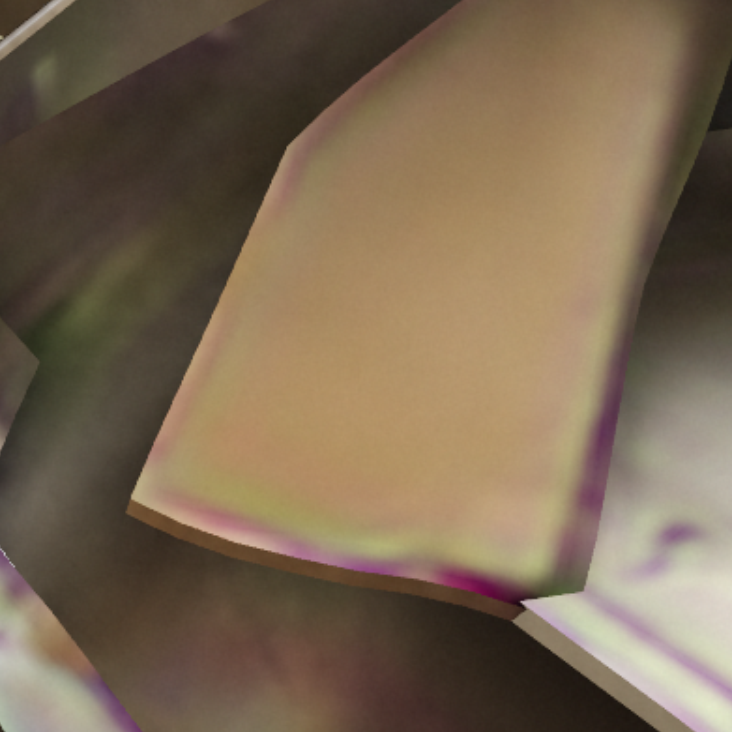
<question>If I'm looking through this camera, how far away is point (697,141)?</question>
<answer>approximately 56.4 centimetres</answer>
<question>How far back from the lens is point (656,324)?</question>
<answer>approximately 56.6 centimetres</answer>
<question>How far is point (279,596) from where the picture was taken?</question>
<answer>approximately 56.0 centimetres</answer>
<question>What distance is point (311,98) from the camera at?</question>
<answer>approximately 58.7 centimetres</answer>
<question>How far does point (697,141) sit from point (279,596)?</question>
<answer>approximately 6.6 centimetres</answer>
<question>Depth to point (133,58), please.</question>
<answer>approximately 64.4 centimetres</answer>
<question>Kindly provide the distance between point (139,244) and point (133,58).</question>
<answer>approximately 6.9 centimetres</answer>
